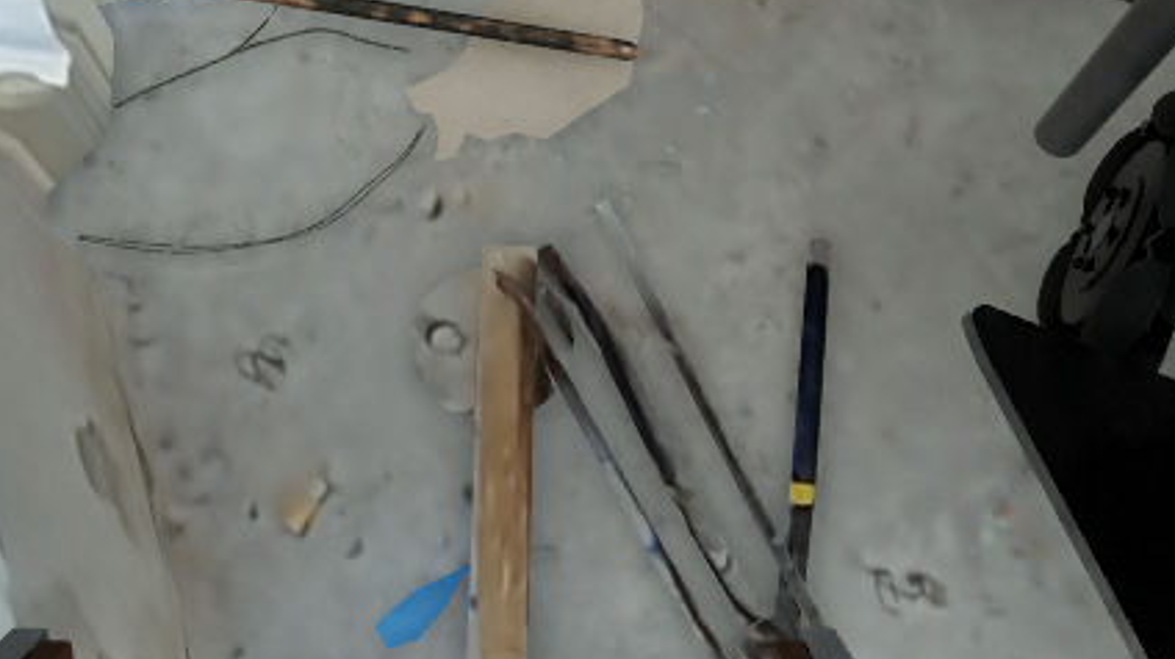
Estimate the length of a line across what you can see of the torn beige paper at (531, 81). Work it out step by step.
Physical size ~ 11.8 cm
Opposite edges: (414, 107), (631, 60)
Apparent size = sqrt((631 - 414)**2 + (107 - 60)**2) = 222 px
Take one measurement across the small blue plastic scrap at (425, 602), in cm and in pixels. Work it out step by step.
Physical size ~ 4.7 cm
Opposite edges: (385, 643), (460, 568)
Apparent size = sqrt((460 - 385)**2 + (643 - 568)**2) = 106 px
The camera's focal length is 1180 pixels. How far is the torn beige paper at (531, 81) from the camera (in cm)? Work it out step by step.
Depth = focal length * physical size / apparent size = 1180 * 11.8 / 222 = 62.7 cm
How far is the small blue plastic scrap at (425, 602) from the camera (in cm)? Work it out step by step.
Depth = focal length * physical size / apparent size = 1180 * 4.7 / 106 = 52.3 cm
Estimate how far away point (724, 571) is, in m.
0.527
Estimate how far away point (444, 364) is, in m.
0.571
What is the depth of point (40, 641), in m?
0.124
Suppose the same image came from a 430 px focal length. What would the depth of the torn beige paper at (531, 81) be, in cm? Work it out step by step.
Depth = focal length * physical size / apparent size = 430 * 11.8 / 222 = 22.9 cm
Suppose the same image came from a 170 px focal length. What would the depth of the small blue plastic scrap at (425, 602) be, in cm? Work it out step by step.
Depth = focal length * physical size / apparent size = 170 * 4.7 / 106 = 7.5 cm
